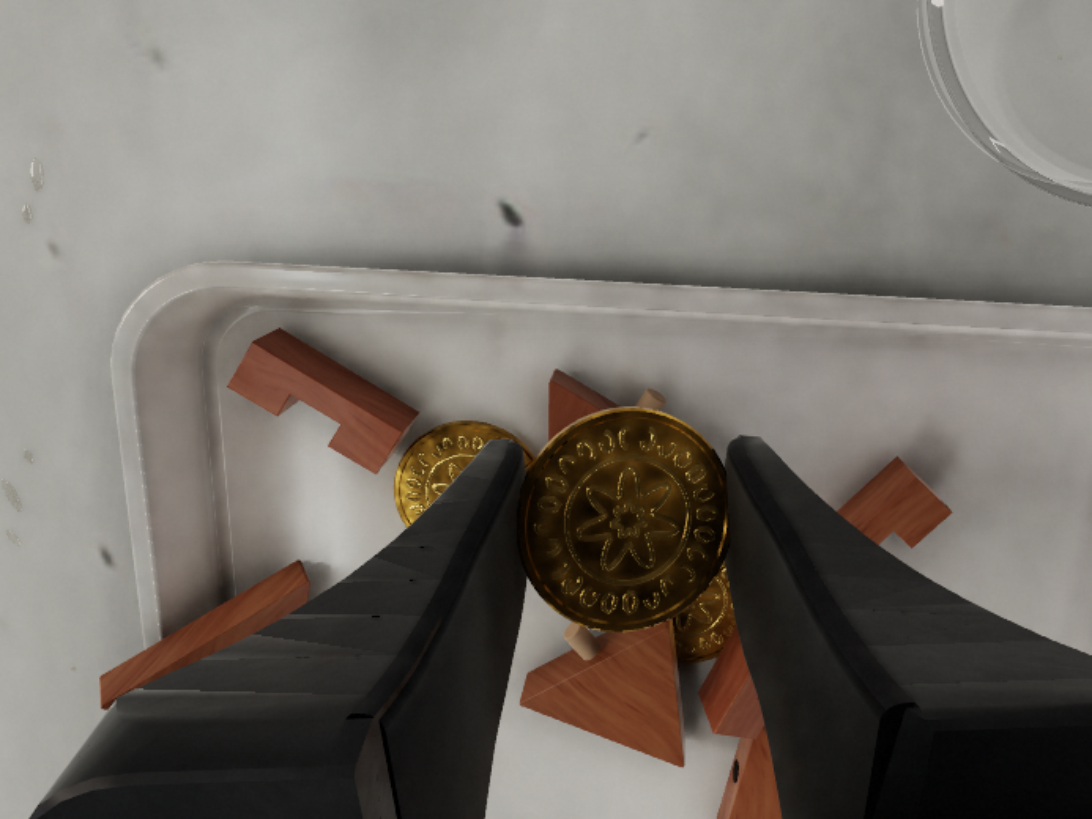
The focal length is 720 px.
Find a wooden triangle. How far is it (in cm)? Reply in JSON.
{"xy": [624, 673], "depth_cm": 16.5}
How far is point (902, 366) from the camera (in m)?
0.160
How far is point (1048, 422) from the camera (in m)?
0.163
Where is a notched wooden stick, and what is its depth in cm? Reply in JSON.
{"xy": [908, 501], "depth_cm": 15.5}
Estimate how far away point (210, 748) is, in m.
0.049
